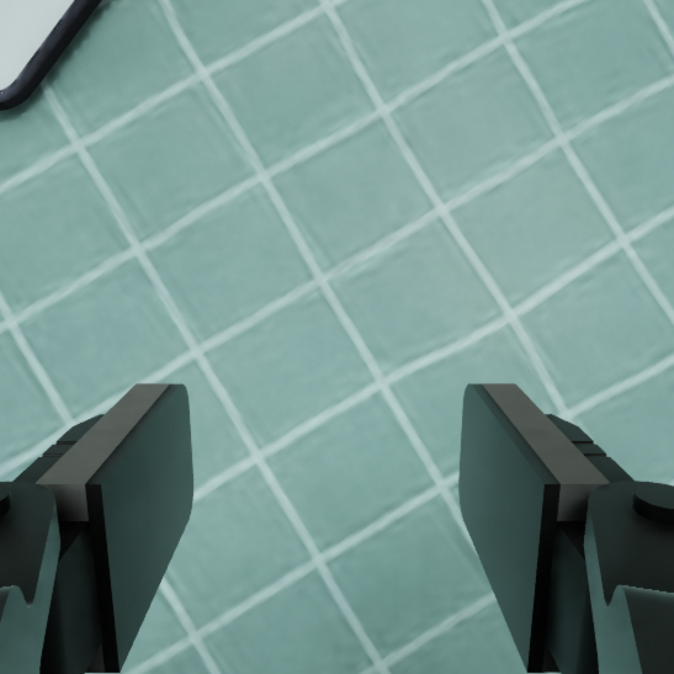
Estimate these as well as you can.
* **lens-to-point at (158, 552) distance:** 8.4cm
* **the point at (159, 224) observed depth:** 22.0cm
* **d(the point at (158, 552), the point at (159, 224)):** 15.4cm
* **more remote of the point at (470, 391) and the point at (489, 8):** the point at (489, 8)
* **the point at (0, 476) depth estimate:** 21.4cm
